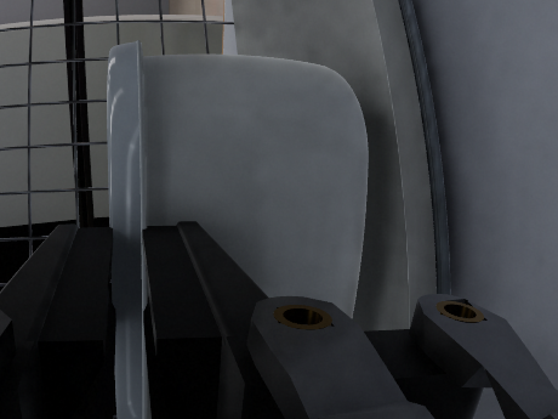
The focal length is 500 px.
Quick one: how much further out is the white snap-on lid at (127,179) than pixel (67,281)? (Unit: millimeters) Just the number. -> 31
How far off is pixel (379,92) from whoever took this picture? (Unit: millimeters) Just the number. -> 136
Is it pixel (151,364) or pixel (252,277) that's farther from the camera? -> pixel (252,277)
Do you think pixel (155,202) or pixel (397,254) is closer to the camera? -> pixel (155,202)
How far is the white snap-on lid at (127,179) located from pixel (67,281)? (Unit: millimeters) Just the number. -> 35
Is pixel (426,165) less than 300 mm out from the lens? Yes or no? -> yes
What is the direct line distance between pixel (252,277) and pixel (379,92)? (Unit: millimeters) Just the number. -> 63
